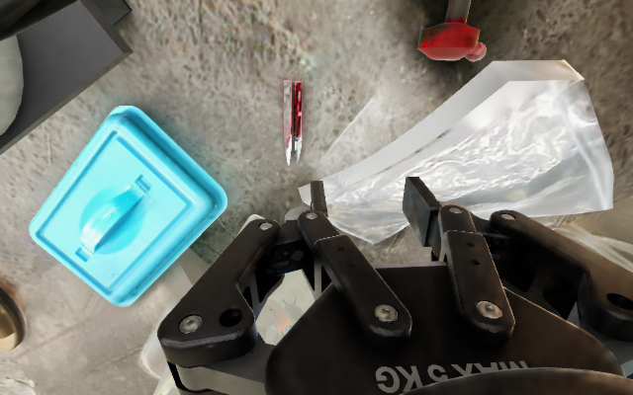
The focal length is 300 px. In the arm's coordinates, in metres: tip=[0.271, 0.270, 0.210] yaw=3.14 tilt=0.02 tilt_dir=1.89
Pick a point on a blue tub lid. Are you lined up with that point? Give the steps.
Blue tub lid: at (152, 181)
Going straight down, the gripper lands at: (330, 108)
Error right in the picture ≈ -0.219 m
Error up in the picture ≈ -0.076 m
Picture right, in the arm's axes = (cos(yaw), sin(yaw)) = (cos(3.14), sin(3.14)) = (-1.000, 0.002)
Picture up, in the arm's axes = (-sin(yaw), cos(yaw)) = (-0.002, -1.000)
Move = error right × picture right + error up × picture up = -0.219 × (-1.000, 0.002) + (-0.076) × (-0.002, -1.000) = (0.219, 0.076) m
New position = tip + move = (0.271, 0.270) + (0.219, 0.076) = (0.490, 0.346) m
Length of the move = √(0.219² + 0.076²) = 0.232 m
Lined up (within 0.02 m)? 0.232 ≥ 0.02, so no
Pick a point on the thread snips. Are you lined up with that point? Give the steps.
Thread snips: at (287, 133)
Going straight down, the gripper lands at: (330, 108)
Error right in the picture ≈ -0.053 m
Error up in the picture ≈ -0.026 m
Picture right, in the arm's axes = (cos(yaw), sin(yaw)) = (cos(3.14), sin(3.14)) = (-1.000, 0.002)
Picture up, in the arm's axes = (-sin(yaw), cos(yaw)) = (-0.002, -1.000)
Move = error right × picture right + error up × picture up = -0.053 × (-1.000, 0.002) + (-0.026) × (-0.002, -1.000) = (0.053, 0.026) m
New position = tip + move = (0.271, 0.270) + (0.053, 0.026) = (0.324, 0.296) m
Length of the move = √(0.053² + 0.026²) = 0.059 m
Lined up (within 0.02 m)? 0.059 ≥ 0.02, so no
